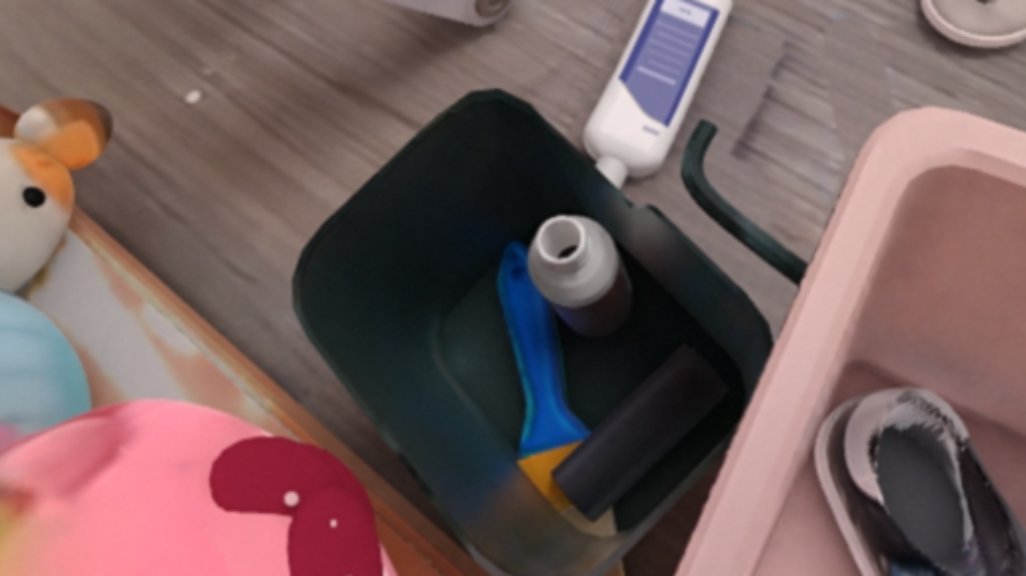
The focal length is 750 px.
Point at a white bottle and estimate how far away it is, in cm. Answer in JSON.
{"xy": [639, 115], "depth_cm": 41.1}
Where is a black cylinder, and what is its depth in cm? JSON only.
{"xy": [599, 456], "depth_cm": 33.8}
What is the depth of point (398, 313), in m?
0.36
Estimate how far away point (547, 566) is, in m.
0.26
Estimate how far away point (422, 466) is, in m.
0.25
